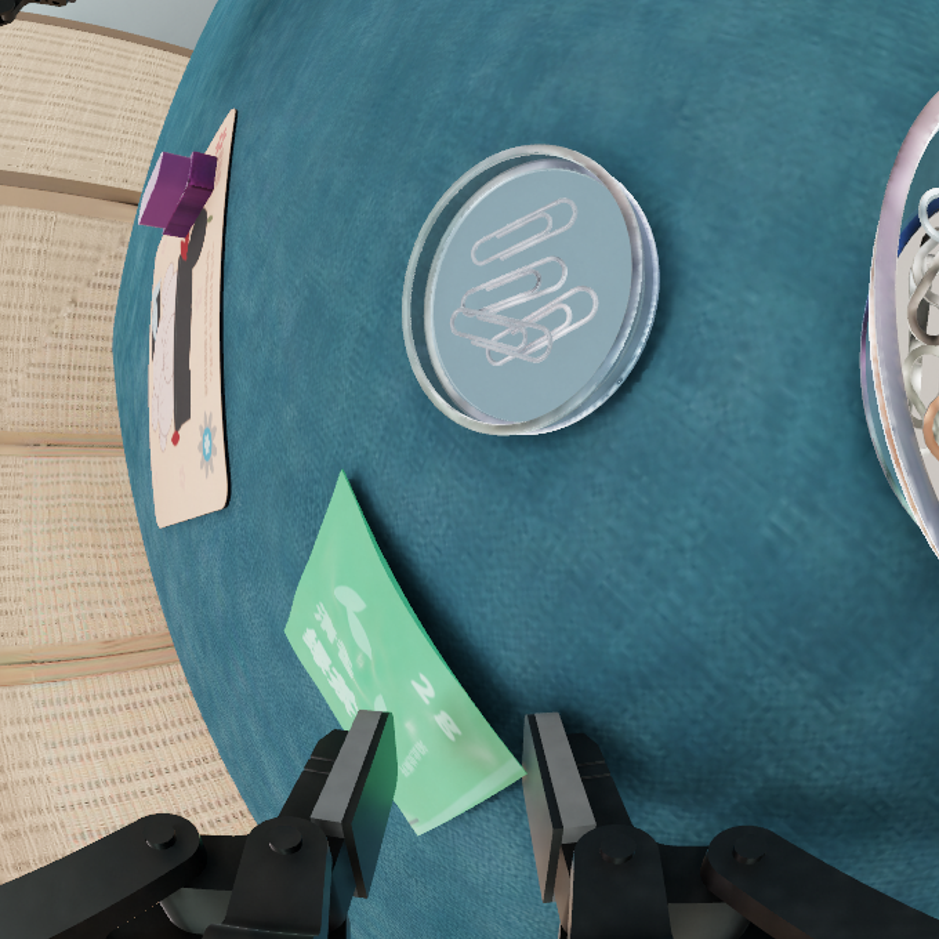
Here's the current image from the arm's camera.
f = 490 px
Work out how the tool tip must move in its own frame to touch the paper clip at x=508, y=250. right by 11 mm, then up by 107 mm, then forward by 14 mm
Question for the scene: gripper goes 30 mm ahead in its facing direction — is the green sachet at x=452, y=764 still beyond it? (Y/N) N
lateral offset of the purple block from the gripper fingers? left by 185 mm
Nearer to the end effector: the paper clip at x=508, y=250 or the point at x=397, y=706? the point at x=397, y=706
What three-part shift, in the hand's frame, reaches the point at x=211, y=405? left by 132 mm, then up by 79 mm, then forward by 142 mm
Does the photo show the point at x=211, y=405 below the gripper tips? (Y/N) N
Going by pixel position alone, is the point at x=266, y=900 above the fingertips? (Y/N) N
